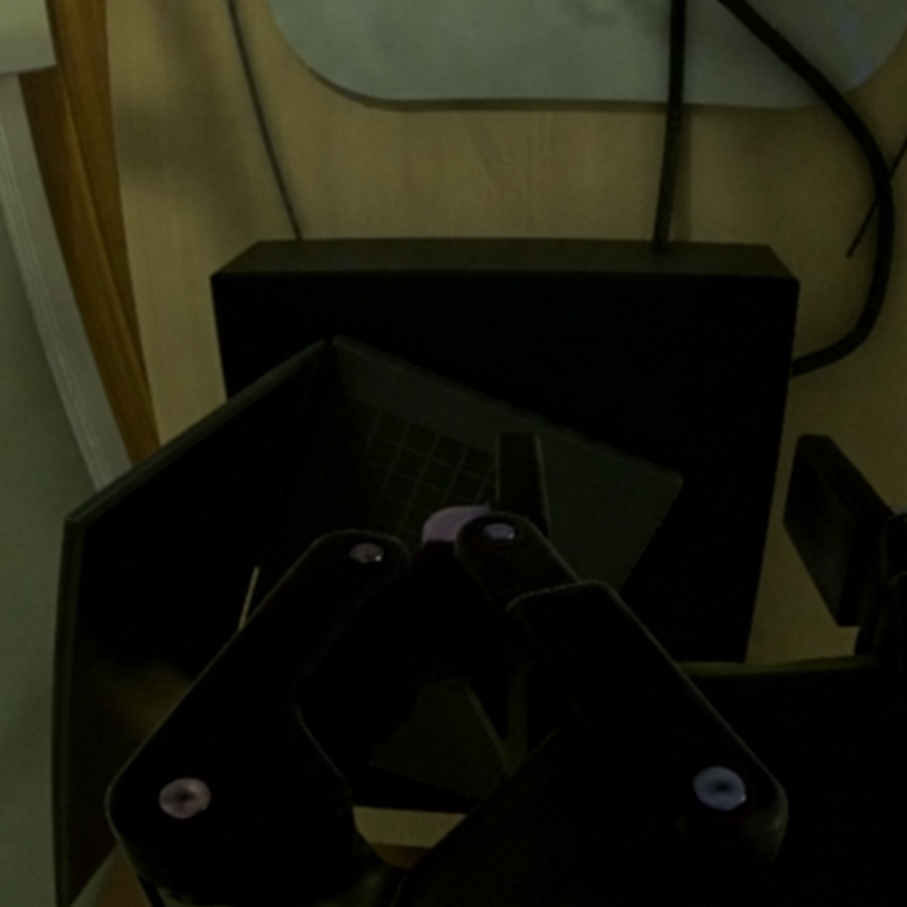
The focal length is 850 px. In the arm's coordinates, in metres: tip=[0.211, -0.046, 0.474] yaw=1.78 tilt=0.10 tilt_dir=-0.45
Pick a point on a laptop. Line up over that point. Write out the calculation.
Laptop: pixel (179, 588)
Spot straight below the gripper: (595, 161)
Offset right in the picture ≈ -0.212 m
Offset up in the picture ≈ -0.185 m
Picture right, in the arm's axes = (cos(yaw), sin(yaw)) = (cos(1.78), sin(1.78)) = (-0.208, 0.978)
Picture up, in the arm's axes = (-sin(yaw), cos(yaw)) = (-0.978, -0.208)
Move = offset right × picture right + offset up × picture up = -0.212 × (-0.208, 0.978) + (-0.185) × (-0.978, -0.208) = (0.225, -0.169) m
Target = tip + move = (0.211, -0.046) + (0.225, -0.169) = (0.436, -0.215) m
Length of the move = √(0.225² + (-0.169)²) = 0.281 m
Lined up already (within 0.02 m)? 0.281 ≥ 0.02, so no
